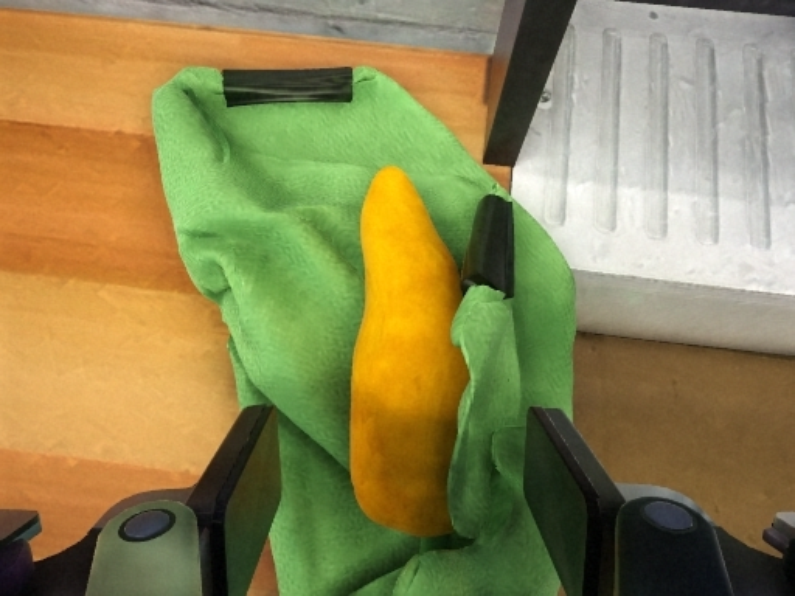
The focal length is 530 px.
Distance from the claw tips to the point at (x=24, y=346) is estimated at 14.6 centimeters.
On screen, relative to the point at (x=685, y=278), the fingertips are lower.
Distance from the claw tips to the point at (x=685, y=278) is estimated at 12.7 centimeters.
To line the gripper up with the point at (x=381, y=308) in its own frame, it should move 0.6 centimeters left and 2.4 centimeters up.
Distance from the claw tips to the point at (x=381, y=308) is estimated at 4.3 centimeters.
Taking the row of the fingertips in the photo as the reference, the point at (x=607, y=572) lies below it.
